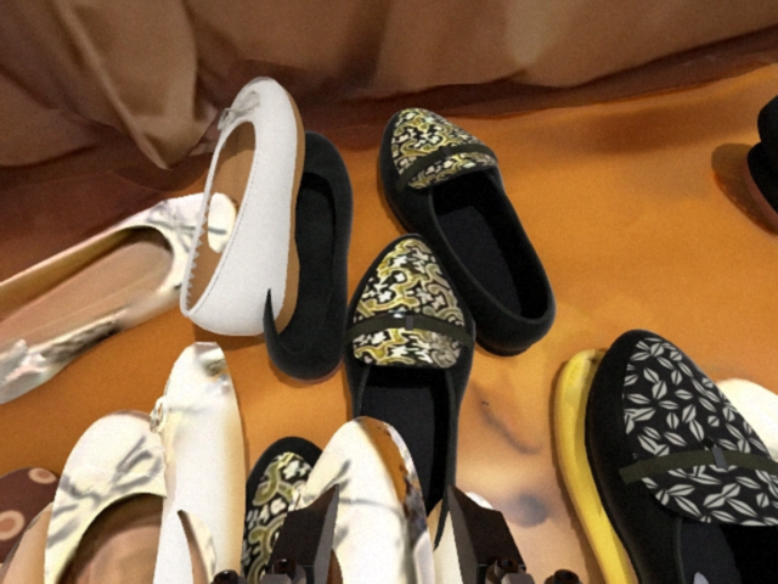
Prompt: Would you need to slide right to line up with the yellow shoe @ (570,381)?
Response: yep

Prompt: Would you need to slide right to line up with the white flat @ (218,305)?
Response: nope

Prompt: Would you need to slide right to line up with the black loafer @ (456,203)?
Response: yep

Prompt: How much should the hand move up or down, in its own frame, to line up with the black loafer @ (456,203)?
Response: up by 5.2 inches

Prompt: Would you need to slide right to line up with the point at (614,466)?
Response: yep

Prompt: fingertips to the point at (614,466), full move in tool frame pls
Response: right by 4.5 inches, then down by 0.8 inches, then forward by 2.6 inches

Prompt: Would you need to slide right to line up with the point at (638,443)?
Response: yep

